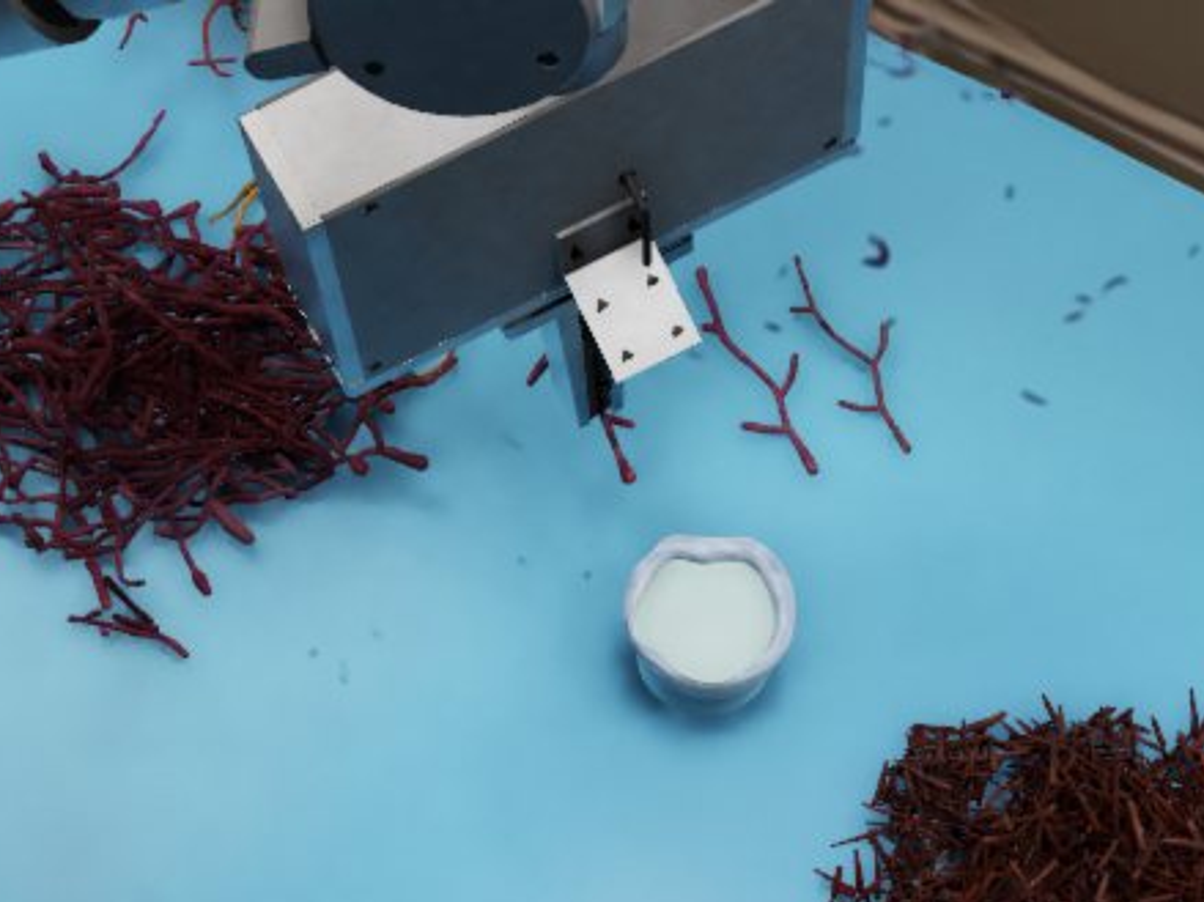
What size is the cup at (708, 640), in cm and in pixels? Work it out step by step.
Real size ≈ 5.8 cm
Opposite edges: (708, 537), (708, 715)
Size in pixels = 715 − 537 = 178 px
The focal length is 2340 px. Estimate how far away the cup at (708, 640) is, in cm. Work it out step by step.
Distance = focal length × real size / size in pixels = 2340 × 5.8 / 178 = 76.2 cm
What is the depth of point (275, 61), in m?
0.468
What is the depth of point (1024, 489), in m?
0.794
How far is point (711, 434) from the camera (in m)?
0.817
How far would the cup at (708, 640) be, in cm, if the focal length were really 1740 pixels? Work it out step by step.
Distance = focal length × real size / size in pixels = 1740 × 5.8 / 178 = 56.7 cm
